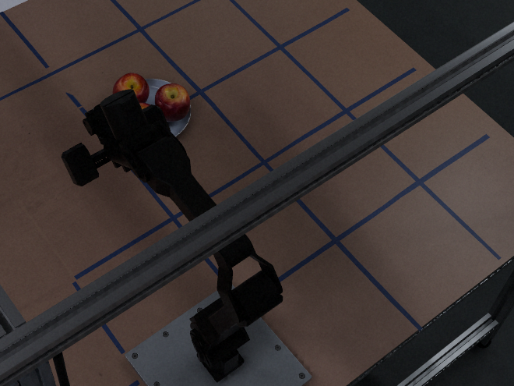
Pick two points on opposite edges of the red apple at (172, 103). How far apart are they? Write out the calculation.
Real span ≈ 8.3 cm
Edge pixels: (172, 83), (172, 121)
Span in pixels = 121 - 83 = 38 px
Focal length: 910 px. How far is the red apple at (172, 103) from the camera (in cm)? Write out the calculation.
Distance = focal length × real span / span in pixels = 910 × 8.3 / 38 = 198.8 cm
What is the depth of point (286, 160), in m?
1.975
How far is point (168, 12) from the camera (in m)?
2.214
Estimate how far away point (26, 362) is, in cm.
77.5
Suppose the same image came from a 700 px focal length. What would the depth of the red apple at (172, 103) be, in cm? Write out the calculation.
Distance = focal length × real span / span in pixels = 700 × 8.3 / 38 = 152.9 cm
